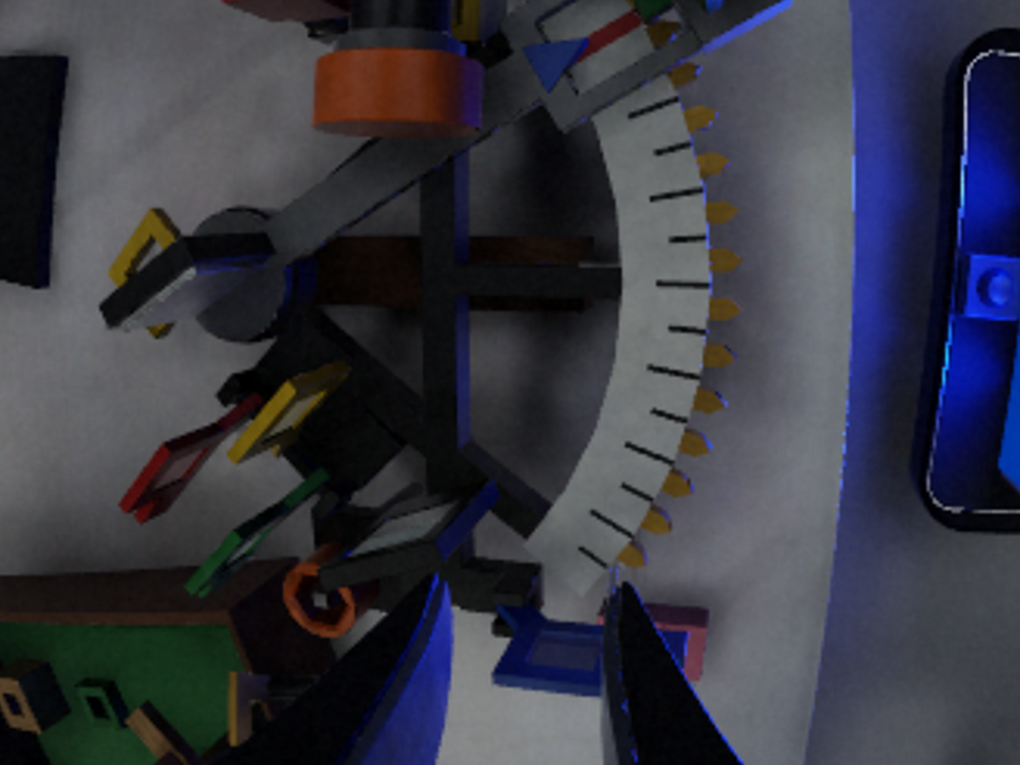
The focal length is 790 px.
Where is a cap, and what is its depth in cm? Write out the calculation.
Pixel: (436, 91)
Edges: (314, 93), (481, 93)
Size in pixels = 481 - 314 = 167 px
Actual size ≈ 3.1 cm
Depth = focal length · actual size / size in pixels = 790 · 3.1 / 167 = 14.7 cm
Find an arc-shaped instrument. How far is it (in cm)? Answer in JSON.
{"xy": [346, 412], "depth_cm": 17.9}
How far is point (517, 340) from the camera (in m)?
0.212
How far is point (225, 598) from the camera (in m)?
0.201
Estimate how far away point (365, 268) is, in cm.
19.7
